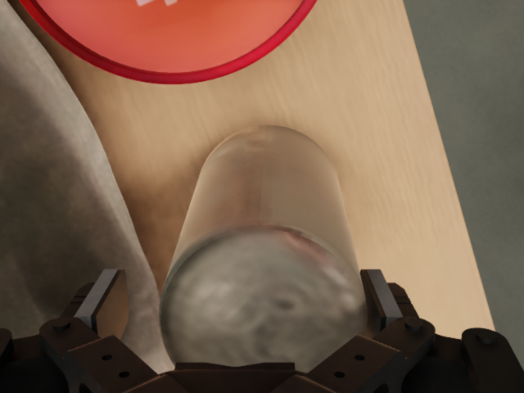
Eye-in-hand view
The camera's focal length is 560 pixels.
(1) For a straight-on approach to point (109, 138), what lateral and vertical repositioning does the gripper need first? A rough figure will do.
Solution: Move the gripper 7 centimetres left and 4 centimetres up.
(2) up or down, tool frame, gripper line to point (126, 101), how far
A rough figure will do.
Solution: Go 6 centimetres up.
(3) Left or right: which way must the jaws travel to line up with point (126, 101)?
Solution: left
(4) What's the sideways correction so the jaws line up with point (101, 244)? A rough figure will do.
Solution: Close to 7 centimetres left.
(5) Is point (101, 244) still farther away than 2.5 centimetres along the line the tool tip is pointing? True or false?
Solution: true
(6) What is the depth gap between the gripper fingertips and point (126, 101), along the approach direction only? A rough figure will do.
Solution: Estimated 8 centimetres.
